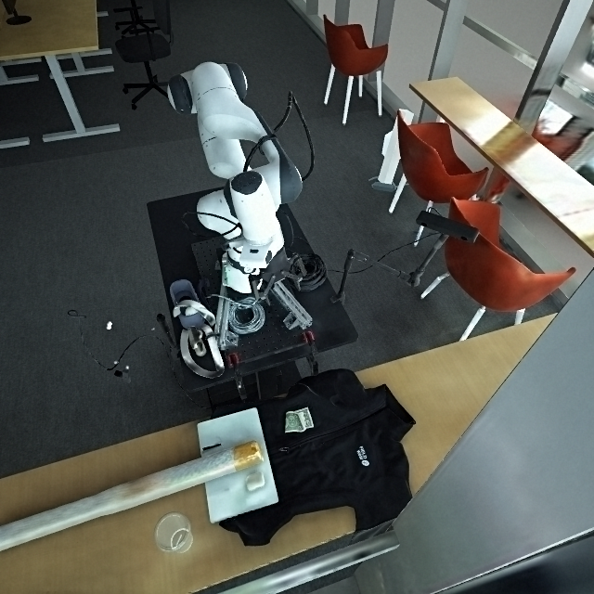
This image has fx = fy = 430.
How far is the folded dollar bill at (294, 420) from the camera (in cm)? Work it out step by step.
True size: about 8.6 cm
Opposite edges: (285, 423), (311, 417)
Size in the image = sqrt((311 - 285)^2 + (423 - 417)^2) = 27 px
Distance = focal length * true size / size in the image = 430 * 8.6 / 27 = 137.0 cm
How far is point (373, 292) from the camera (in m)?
2.684
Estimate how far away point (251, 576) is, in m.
1.727
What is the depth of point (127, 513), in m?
1.237
